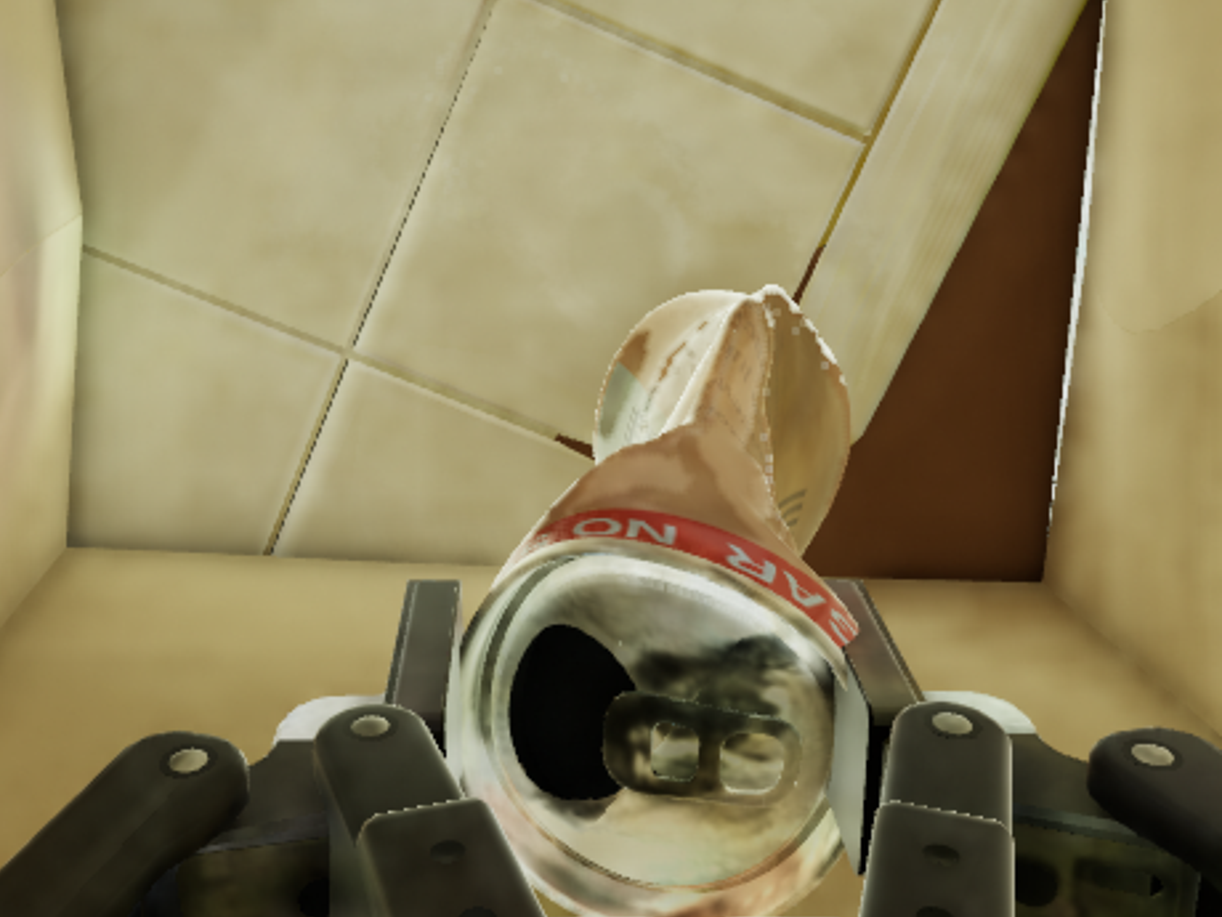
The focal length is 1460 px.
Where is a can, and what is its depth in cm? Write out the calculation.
Location: (596, 639)
Opposite edges: (480, 603), (841, 603)
Size in pixels = 841 - 480 = 361 px
Real size ≈ 4.4 cm
Distance from the camera = focal length · real size / size in pixels = 1460 · 4.4 / 361 = 17.8 cm
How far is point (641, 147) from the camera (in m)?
0.40
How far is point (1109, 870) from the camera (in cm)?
14.4
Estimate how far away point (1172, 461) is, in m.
0.33
